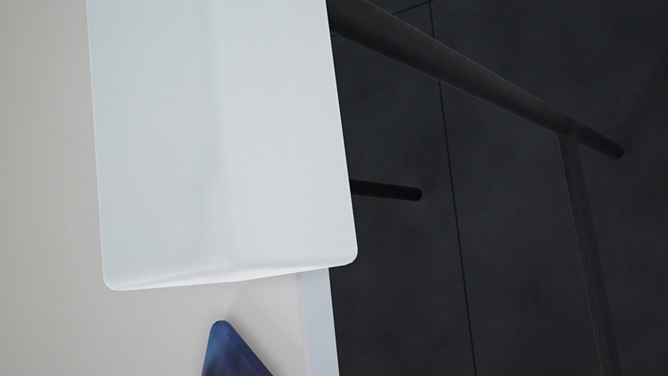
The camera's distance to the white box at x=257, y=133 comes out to 146 millimetres.
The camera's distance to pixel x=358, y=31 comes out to 313 millimetres.
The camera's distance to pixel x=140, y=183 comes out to 151 millimetres.
